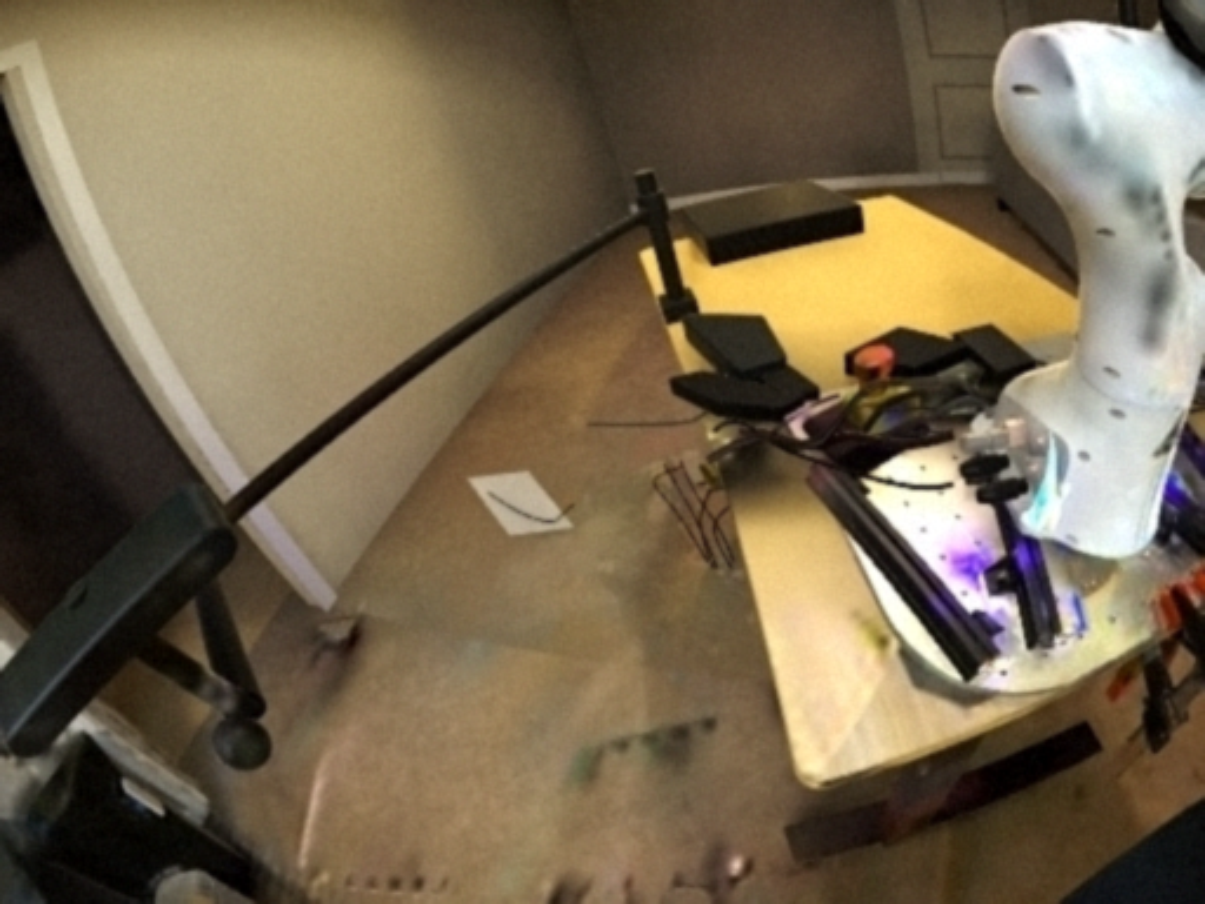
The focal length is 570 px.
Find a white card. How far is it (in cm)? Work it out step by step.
Pixel: (514, 523)
Edges: (499, 520), (539, 487)
Size in pixels = sqrt((539 - 499)^2 + (520 - 487)^2) = 52 px
True size ≈ 18.5 cm
Distance = focal length * true size / size in pixels = 570 * 18.5 / 52 = 202.8 cm
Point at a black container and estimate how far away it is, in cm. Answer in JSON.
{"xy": [158, 839], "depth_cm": 83.1}
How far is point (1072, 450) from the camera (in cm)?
33.0
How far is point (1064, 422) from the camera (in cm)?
34.2
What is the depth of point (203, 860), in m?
0.915
